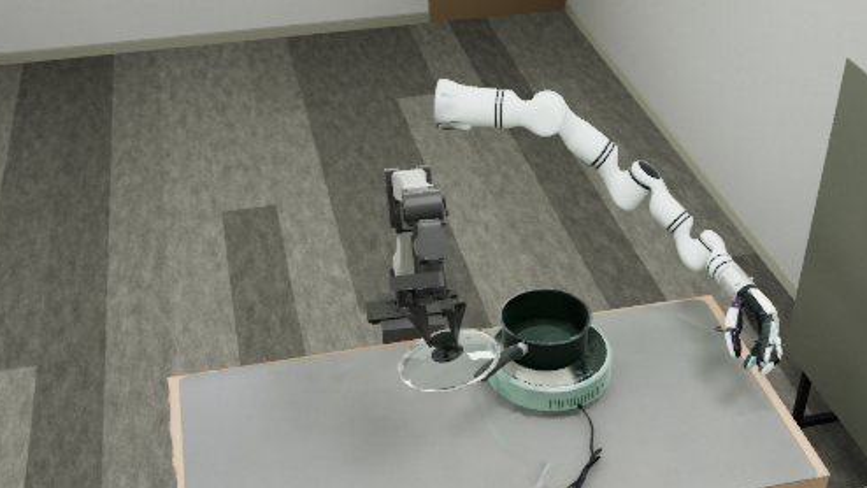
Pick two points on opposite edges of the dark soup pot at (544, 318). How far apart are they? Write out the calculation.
Physical size ≈ 17.4 cm
Edge pixels: (501, 330), (584, 352)
Size in the image = √((584 − 501)² + (352 − 330)²) = 86 px
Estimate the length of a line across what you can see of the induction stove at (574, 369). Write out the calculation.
Physical size ≈ 23.9 cm
Edge pixels: (508, 400), (612, 353)
Size in the image = √((612 − 508)² + (400 − 353)²) = 114 px
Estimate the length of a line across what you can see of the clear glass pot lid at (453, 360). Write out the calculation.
Physical size ≈ 19.1 cm
Edge pixels: (398, 365), (500, 356)
Size in the image = √((500 − 398)² + (365 − 356)²) = 102 px
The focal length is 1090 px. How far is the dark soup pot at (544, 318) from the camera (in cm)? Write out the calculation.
Depth = focal length × physical size ÷ size in the image = 1090 × 17.4 ÷ 86 = 220.5 cm
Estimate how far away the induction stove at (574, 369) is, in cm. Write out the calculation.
Depth = focal length × physical size ÷ size in the image = 1090 × 23.9 ÷ 114 = 228.5 cm
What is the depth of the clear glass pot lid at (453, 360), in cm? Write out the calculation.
Depth = focal length × physical size ÷ size in the image = 1090 × 19.1 ÷ 102 = 204.1 cm
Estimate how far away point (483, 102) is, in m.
2.362
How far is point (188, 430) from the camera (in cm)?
219.5
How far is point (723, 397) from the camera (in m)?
2.292
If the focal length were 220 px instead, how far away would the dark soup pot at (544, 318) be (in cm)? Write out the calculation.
Depth = focal length × physical size ÷ size in the image = 220 × 17.4 ÷ 86 = 44.5 cm
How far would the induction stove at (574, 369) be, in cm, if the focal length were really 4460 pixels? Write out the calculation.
Depth = focal length × physical size ÷ size in the image = 4460 × 23.9 ÷ 114 = 935.0 cm
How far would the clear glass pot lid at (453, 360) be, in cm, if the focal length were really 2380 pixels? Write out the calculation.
Depth = focal length × physical size ÷ size in the image = 2380 × 19.1 ÷ 102 = 445.7 cm
